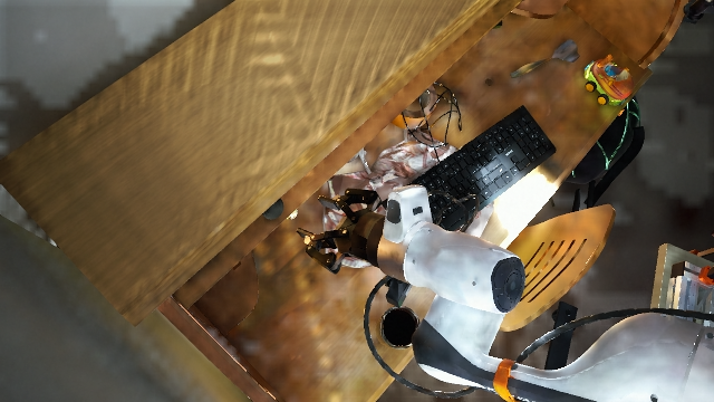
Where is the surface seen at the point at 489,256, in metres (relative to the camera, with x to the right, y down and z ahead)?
(0.156, 0.065, 0.584)

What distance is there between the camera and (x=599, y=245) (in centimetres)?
105.8

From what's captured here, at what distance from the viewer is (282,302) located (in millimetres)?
955

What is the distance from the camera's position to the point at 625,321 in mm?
563

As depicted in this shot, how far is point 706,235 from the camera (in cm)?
201.1

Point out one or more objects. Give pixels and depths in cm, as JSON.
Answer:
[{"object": "toy car", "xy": [599, 79], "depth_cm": 120.1}, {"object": "metal spoon", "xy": [572, 54], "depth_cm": 124.6}]

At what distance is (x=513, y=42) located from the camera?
1246mm

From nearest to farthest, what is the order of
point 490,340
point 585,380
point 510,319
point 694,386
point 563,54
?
point 694,386 → point 585,380 → point 490,340 → point 510,319 → point 563,54

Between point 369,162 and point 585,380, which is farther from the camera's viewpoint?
point 369,162

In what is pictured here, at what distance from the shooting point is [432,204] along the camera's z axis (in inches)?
40.09

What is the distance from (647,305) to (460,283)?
64.40 inches

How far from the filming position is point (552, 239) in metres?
1.22

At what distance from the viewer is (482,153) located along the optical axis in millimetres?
1087

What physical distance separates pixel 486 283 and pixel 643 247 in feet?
5.53

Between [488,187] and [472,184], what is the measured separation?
0.118 feet

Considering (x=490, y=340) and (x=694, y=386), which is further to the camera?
(x=490, y=340)

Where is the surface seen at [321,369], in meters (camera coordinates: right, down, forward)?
(-0.066, 0.314, 0.928)

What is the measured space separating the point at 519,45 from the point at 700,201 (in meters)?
1.36
